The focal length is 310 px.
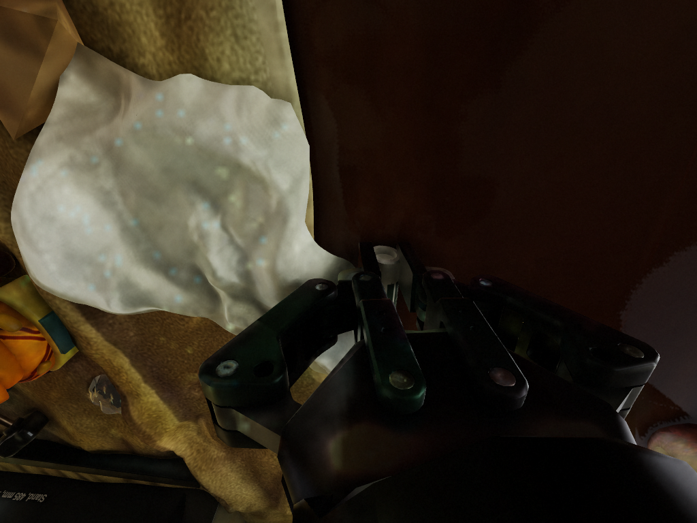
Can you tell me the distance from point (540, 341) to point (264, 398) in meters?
0.100

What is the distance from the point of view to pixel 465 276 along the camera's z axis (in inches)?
7.01

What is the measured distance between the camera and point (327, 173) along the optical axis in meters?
0.156

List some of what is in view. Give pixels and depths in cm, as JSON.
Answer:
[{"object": "white tissue", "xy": [109, 214], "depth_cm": 13.5}]

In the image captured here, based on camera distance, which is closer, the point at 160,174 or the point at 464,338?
the point at 464,338

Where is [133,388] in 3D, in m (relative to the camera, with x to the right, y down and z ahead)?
(-0.168, 0.099, 0.240)

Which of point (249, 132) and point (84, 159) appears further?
point (84, 159)

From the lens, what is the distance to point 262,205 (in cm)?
12.0

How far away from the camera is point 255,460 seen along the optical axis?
0.989 ft

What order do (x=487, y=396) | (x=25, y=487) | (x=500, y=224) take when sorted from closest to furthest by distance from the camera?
(x=487, y=396) → (x=500, y=224) → (x=25, y=487)

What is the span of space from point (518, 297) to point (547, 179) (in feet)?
0.222

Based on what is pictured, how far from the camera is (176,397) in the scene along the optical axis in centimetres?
25.4

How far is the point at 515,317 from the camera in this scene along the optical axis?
0.395 ft

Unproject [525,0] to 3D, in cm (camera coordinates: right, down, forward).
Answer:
(6.5, -9.6, 11.3)

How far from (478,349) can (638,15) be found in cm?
13.5

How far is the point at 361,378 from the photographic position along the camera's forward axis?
8.3 centimetres

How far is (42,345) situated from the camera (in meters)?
0.202

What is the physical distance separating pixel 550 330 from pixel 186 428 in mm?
311
